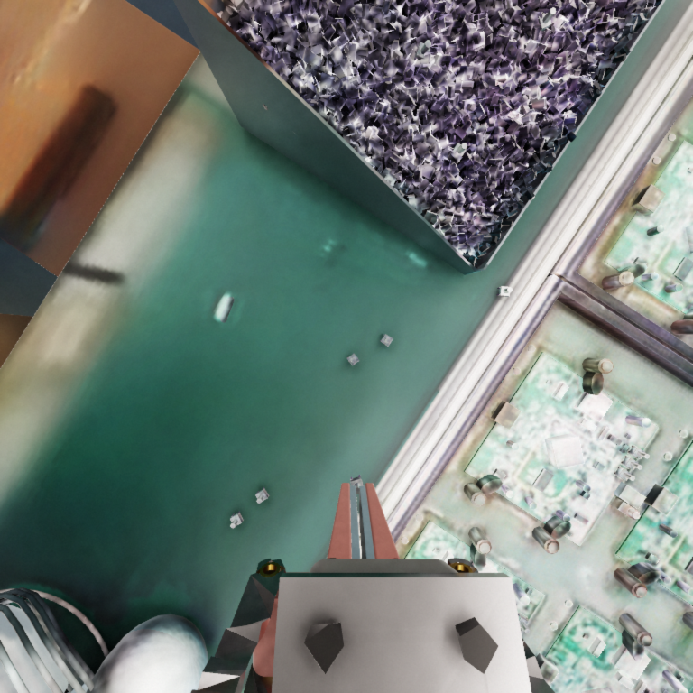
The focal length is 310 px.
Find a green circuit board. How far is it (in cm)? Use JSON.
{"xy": [548, 431], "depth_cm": 21.4}
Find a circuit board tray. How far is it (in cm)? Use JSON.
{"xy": [552, 319], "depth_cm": 21.4}
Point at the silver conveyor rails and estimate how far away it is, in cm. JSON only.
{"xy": [652, 101], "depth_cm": 20.4}
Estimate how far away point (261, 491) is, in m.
0.207
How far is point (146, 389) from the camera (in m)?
0.212
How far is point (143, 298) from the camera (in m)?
0.211
